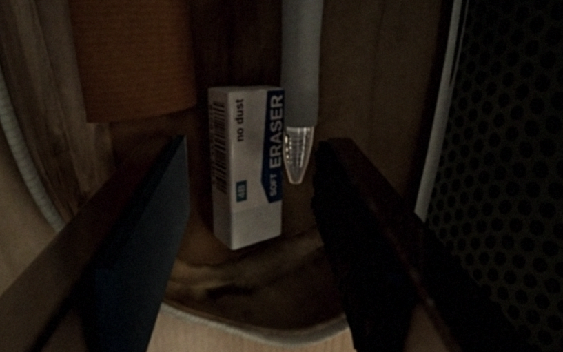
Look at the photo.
From this vantage point, how far off is the clear grey pen at x=305, y=27? Round it. Tell me briefly.
Somewhere near 10 cm.
How far into the scene is pixel x=189, y=319, counting from the camera? Round it. Answer in a sentence.
The depth is 9 cm.
In this picture, how far from the camera is pixel x=561, y=344? Round it. Answer in a sentence.
The camera is 9 cm from pixel x=561, y=344.
